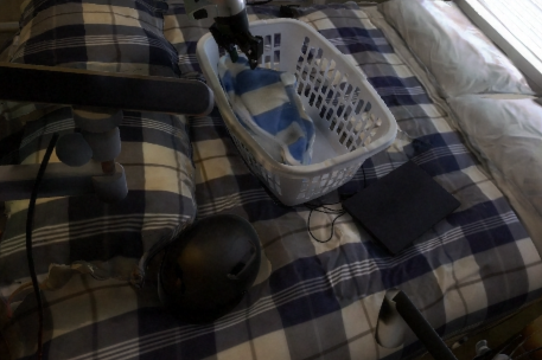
Q: I'm curious how wide the black helmet @ column 201, row 270 is.
A: 0.27 m.
Q: distance camera the laptop @ column 405, row 195
A: 1.40 m.
